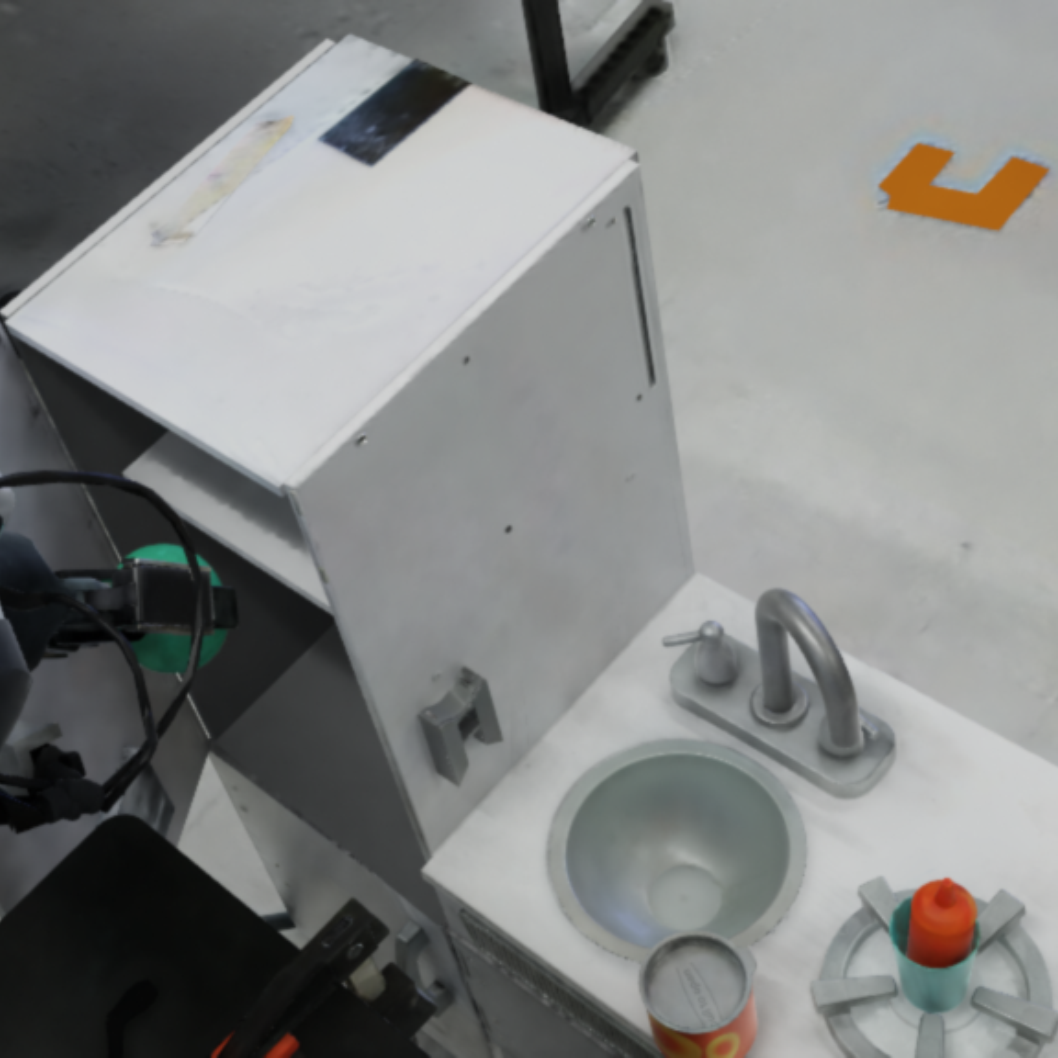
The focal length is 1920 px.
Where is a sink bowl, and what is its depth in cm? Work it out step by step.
Position in the image: (623, 829)
Opposite edges: (549, 868), (804, 829)
Size in pixels = sqrt((804 - 549)^2 + (868 - 829)^2) = 258 px
Real size ≈ 16.5 cm
Depth = focal length * real size / size in pixels = 1920 * 16.5 / 258 = 122.8 cm
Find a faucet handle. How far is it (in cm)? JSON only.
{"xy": [722, 664], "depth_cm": 127.9}
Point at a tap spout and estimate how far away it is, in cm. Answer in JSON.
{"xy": [840, 709], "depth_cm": 113.5}
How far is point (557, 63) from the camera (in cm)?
230.0
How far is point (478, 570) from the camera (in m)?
1.17
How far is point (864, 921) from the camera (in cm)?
117.1
